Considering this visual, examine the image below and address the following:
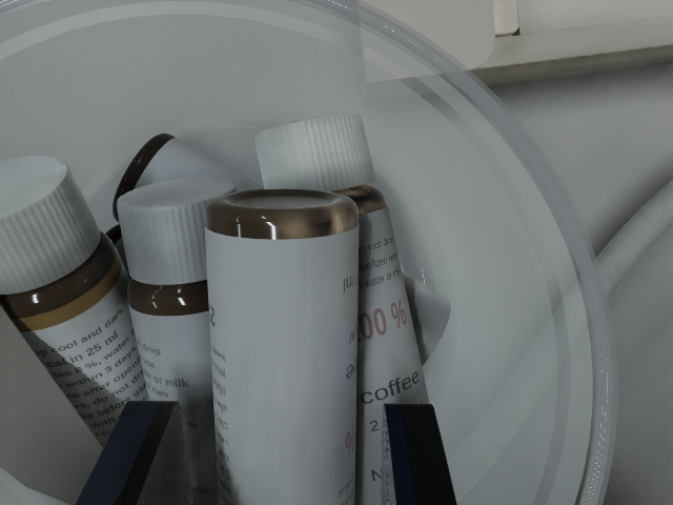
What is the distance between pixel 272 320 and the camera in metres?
0.085

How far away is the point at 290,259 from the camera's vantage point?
83mm

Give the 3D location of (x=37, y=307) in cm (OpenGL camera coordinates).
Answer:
(-4.8, -0.9, -9.5)

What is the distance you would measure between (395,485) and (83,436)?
57 mm

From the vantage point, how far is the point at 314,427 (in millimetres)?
90

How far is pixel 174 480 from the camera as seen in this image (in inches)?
3.40

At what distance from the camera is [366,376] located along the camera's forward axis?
0.353 feet

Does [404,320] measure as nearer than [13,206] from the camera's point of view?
No

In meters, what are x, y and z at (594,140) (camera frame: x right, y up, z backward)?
(0.068, 0.029, -0.157)

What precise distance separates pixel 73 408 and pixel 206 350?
0.023 meters

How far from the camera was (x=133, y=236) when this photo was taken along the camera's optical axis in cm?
9.9

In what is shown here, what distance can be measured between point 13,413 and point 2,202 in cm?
3.6

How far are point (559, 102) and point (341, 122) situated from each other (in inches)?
3.05

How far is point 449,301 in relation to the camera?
14.0 cm

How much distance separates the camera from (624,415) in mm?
161

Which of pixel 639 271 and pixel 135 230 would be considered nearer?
pixel 135 230

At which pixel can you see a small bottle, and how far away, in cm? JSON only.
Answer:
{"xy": [300, 236], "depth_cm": 8.2}

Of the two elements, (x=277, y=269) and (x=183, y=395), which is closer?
(x=277, y=269)
